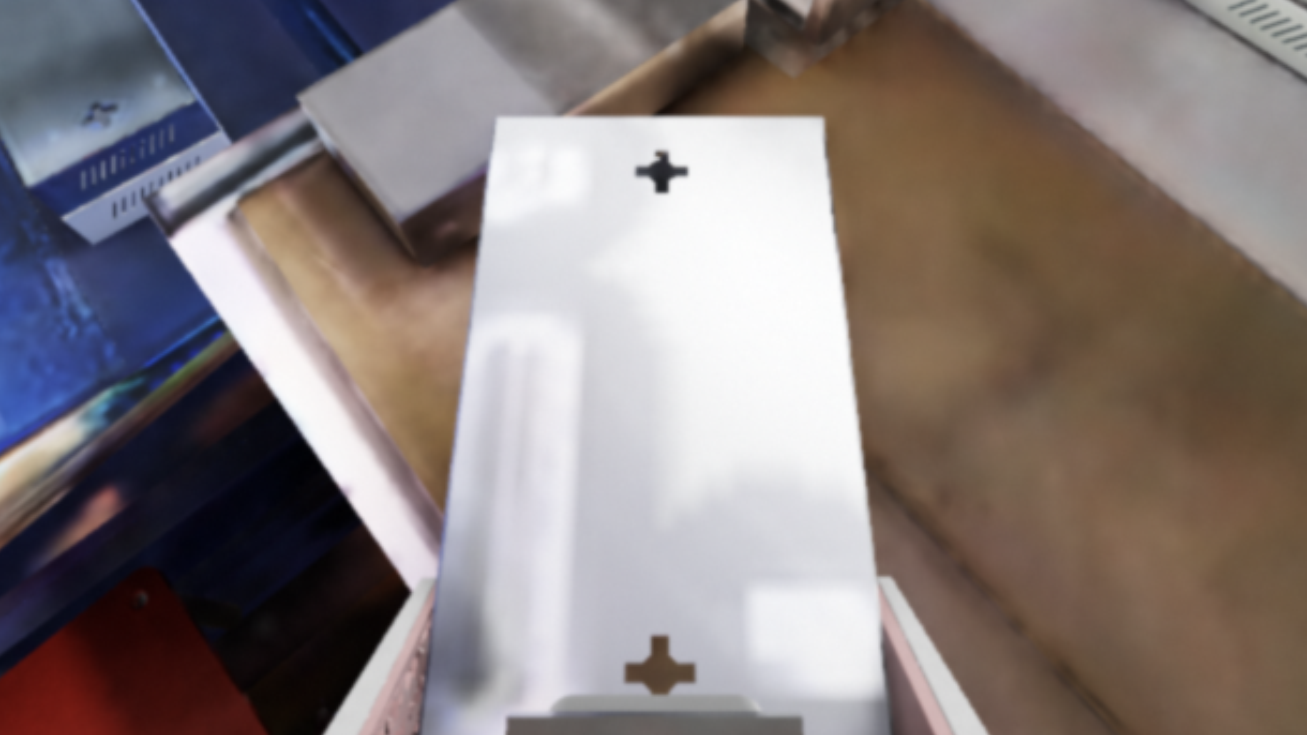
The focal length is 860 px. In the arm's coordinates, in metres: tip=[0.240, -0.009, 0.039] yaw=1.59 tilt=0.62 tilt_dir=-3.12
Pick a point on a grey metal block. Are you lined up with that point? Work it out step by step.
Grey metal block: at (446, 82)
Where the gripper would land if it went straight down: (659, 645)
Gap right in the image ~ -0.082 m
Gap up in the image ~ 0.203 m
Image right, in the arm's axes = (cos(yaw), sin(yaw)) = (cos(1.59), sin(1.59)) = (-0.019, 1.000)
Image up, in the arm's axes = (-sin(yaw), cos(yaw)) = (-1.000, -0.019)
Move = gap right * image right + gap up * image up = -0.082 * (-0.019, 1.000) + 0.203 * (-1.000, -0.019) = (-0.201, -0.086) m
Goal = tip + move = (0.240, -0.009) + (-0.201, -0.086) = (0.039, -0.095) m
Length of the move = sqrt((-0.201)**2 + (-0.086)**2) = 0.219 m
Lined up (within 0.02 m)? 0.219 >= 0.02, so no
